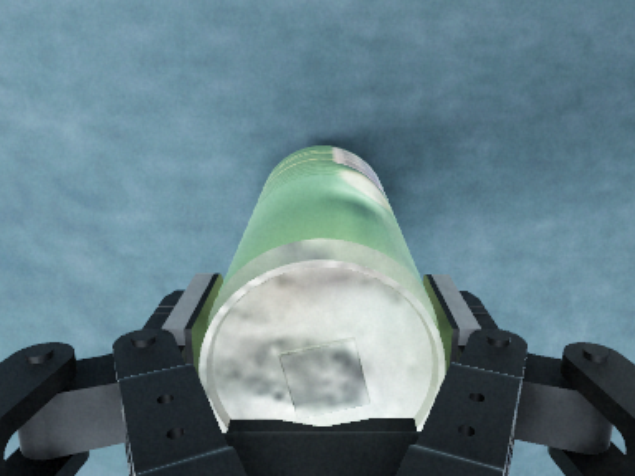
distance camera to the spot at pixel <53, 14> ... 237 mm
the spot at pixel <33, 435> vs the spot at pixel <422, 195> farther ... the spot at pixel <422, 195>
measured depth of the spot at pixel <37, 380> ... 99 mm
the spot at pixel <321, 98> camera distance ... 245 mm
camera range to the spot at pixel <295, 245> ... 125 mm
